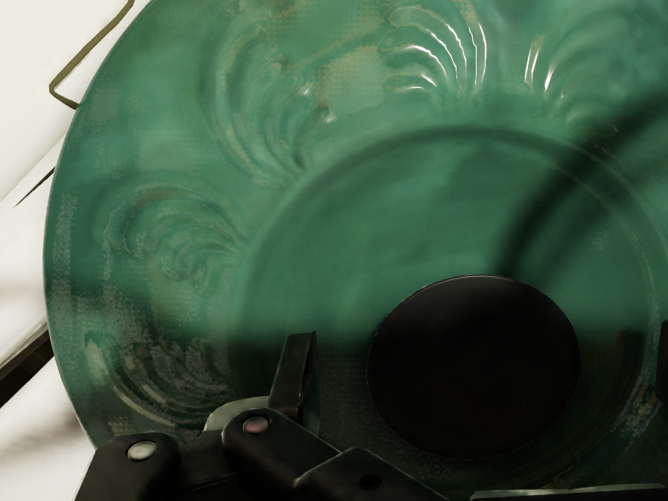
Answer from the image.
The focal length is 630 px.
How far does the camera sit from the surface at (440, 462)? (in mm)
Estimated at 189 mm.
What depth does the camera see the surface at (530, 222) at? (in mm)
Roughly 164 mm.
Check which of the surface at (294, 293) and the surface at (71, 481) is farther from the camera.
The surface at (71, 481) lies farther out.
